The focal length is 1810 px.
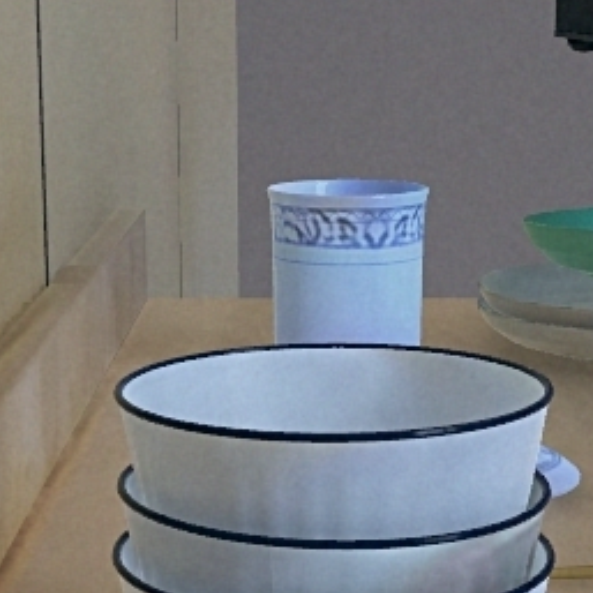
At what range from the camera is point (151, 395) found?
0.490 meters

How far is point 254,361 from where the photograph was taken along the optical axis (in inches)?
20.42

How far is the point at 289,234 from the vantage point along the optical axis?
0.928 m

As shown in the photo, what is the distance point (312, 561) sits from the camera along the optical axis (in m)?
0.422

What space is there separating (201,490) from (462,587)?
0.067 metres

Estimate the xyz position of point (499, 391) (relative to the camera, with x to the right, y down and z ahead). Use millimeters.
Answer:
(56, 26, 497)

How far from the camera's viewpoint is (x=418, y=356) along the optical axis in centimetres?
51.7

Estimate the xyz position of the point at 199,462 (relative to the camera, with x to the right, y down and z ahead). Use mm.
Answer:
(-23, 40, 428)

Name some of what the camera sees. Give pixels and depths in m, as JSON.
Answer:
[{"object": "white bowl", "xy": [326, 467], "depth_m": 0.417}, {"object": "grey green plate", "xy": [543, 335], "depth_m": 1.004}]

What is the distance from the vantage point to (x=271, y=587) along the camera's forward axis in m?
0.426

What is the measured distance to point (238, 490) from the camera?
0.425 metres

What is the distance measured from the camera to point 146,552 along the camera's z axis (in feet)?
1.481
